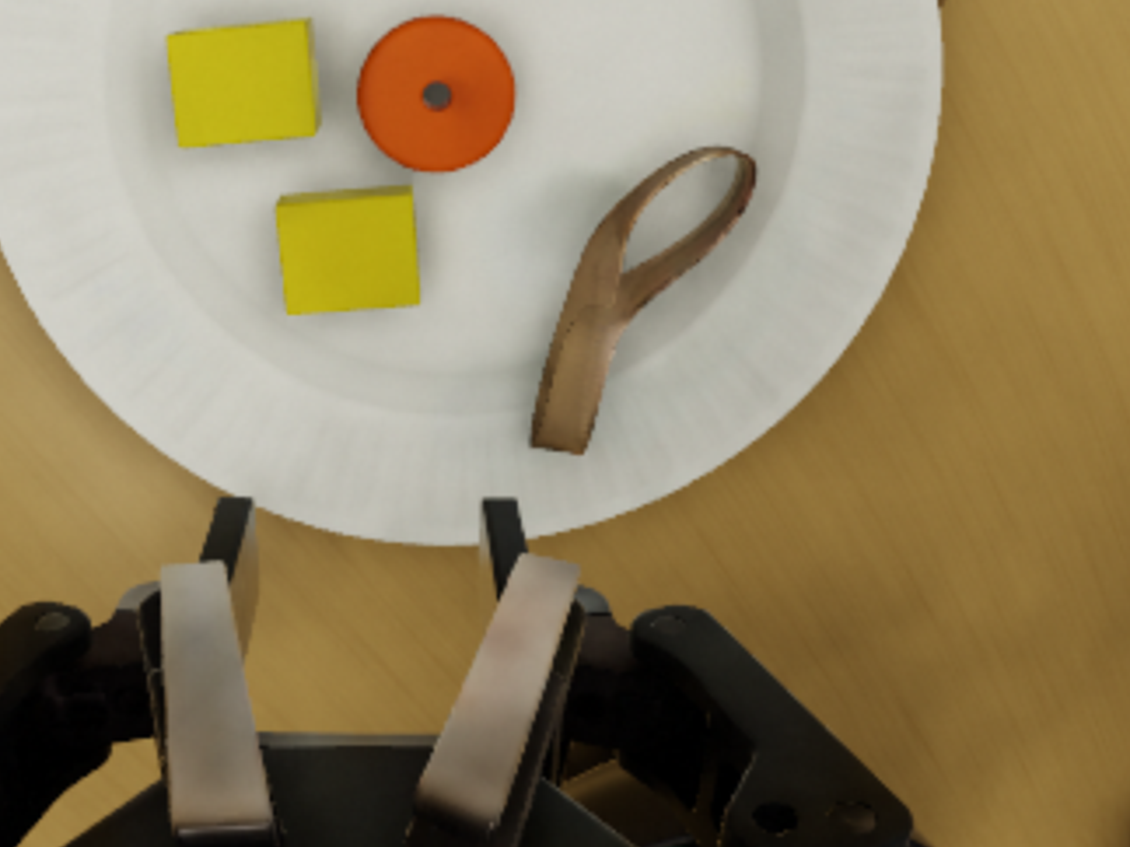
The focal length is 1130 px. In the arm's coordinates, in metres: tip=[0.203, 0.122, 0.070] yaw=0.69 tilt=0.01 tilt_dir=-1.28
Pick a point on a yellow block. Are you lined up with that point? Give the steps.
Yellow block: pixel (376, 257)
Where the gripper would land: (377, 413)
Offset right in the picture ≈ 0.001 m
Offset up in the picture ≈ 0.041 m
Picture right, in the arm's axes = (cos(yaw), sin(yaw)) = (cos(0.69), sin(0.69)) = (0.771, 0.637)
Picture up, in the arm's axes = (-sin(yaw), cos(yaw)) = (-0.637, 0.771)
Move = offset right × picture right + offset up × picture up = 0.001 × (0.771, 0.637) + 0.041 × (-0.637, 0.771) = (-0.025, 0.032) m
Goal = tip + move = (0.203, 0.122) + (-0.025, 0.032) = (0.178, 0.154) m
Length of the move = √((-0.025)² + 0.032²) = 0.041 m
Lined up (within 0.02 m)? 0.041 ≥ 0.02, so no
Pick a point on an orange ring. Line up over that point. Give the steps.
Orange ring: pixel (411, 57)
Where the gripper would land: (377, 413)
Offset right in the picture ≈ 0.009 m
Offset up in the picture ≈ 0.086 m
Picture right, in the arm's axes = (cos(yaw), sin(yaw)) = (cos(0.69), sin(0.69)) = (0.771, 0.637)
Picture up, in the arm's axes = (-sin(yaw), cos(yaw)) = (-0.637, 0.771)
Move = offset right × picture right + offset up × picture up = 0.009 × (0.771, 0.637) + 0.086 × (-0.637, 0.771) = (-0.048, 0.072) m
Goal = tip + move = (0.203, 0.122) + (-0.048, 0.072) = (0.155, 0.194) m
Length of the move = √((-0.048)² + 0.072²) = 0.087 m
Already lined up (within 0.02 m)? 0.087 ≥ 0.02, so no
